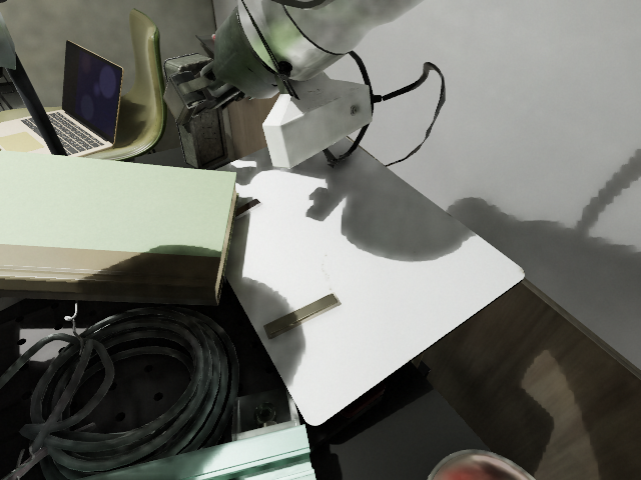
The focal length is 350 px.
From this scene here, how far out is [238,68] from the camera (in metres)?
0.300

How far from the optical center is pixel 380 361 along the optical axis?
24.5 centimetres

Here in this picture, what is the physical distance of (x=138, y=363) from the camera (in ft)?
0.890

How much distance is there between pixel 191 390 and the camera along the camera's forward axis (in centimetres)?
23.9

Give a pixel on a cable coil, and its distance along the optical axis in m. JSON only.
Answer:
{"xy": [86, 455], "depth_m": 0.216}

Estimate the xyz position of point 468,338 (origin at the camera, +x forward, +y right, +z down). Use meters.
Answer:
(0.619, 0.258, 0.173)

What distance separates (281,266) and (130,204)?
0.141m

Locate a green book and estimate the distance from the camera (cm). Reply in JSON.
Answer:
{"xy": [157, 244], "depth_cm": 28.2}

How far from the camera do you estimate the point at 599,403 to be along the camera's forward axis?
1.444 feet

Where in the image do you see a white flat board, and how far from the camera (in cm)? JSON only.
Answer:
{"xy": [334, 222], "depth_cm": 33.6}

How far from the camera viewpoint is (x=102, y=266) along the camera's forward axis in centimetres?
26.3

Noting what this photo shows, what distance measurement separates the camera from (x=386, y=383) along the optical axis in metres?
0.279

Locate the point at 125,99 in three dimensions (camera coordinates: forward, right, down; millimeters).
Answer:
(1186, -653, -472)

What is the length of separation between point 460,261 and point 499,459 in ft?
0.473

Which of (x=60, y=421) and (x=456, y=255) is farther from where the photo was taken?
(x=456, y=255)

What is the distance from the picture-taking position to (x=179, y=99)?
1.048 ft

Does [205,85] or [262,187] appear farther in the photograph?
[262,187]

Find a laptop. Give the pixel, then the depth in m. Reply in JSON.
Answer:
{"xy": [83, 113], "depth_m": 1.043}

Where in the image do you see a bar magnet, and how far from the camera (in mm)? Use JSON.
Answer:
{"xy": [291, 323], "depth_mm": 268}

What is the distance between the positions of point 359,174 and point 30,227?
0.293m

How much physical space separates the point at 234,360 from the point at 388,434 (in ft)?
0.407
